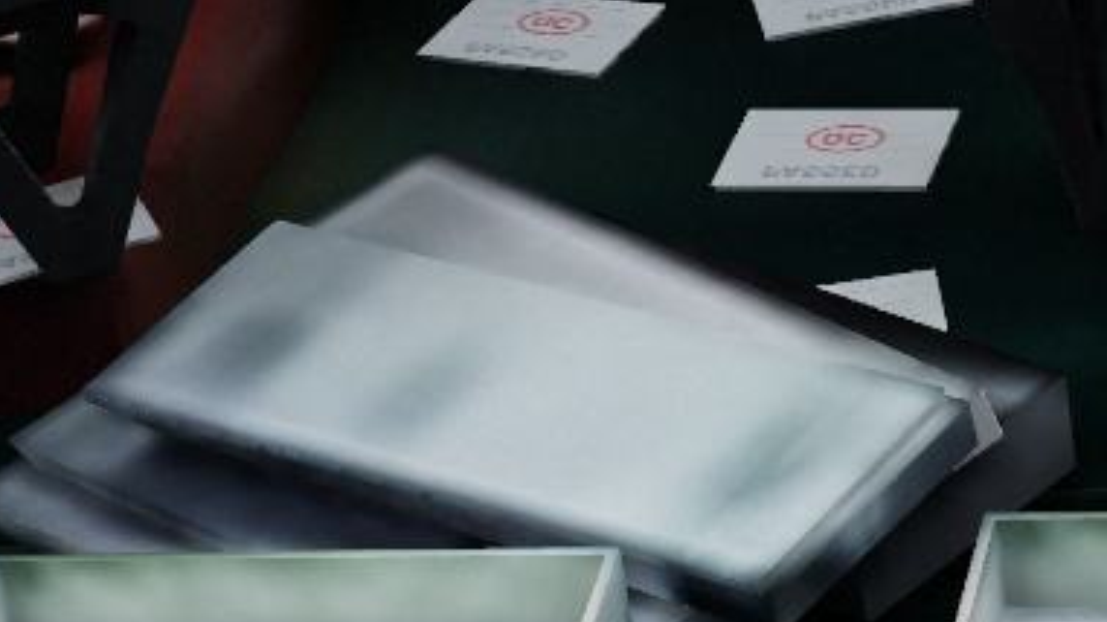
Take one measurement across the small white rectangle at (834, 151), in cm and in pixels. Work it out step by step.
Physical size ~ 4.6 cm
Opposite edges: (729, 151), (943, 151)
Size in the image = 943 - 729 = 214 px
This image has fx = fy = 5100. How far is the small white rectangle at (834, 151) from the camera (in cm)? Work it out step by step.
Distance = focal length * physical size / size in the image = 5100 * 4.6 / 214 = 109.6 cm
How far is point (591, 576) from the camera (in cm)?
86.2
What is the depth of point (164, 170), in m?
1.039
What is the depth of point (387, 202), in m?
1.006
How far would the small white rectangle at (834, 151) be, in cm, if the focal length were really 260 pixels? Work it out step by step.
Distance = focal length * physical size / size in the image = 260 * 4.6 / 214 = 5.6 cm
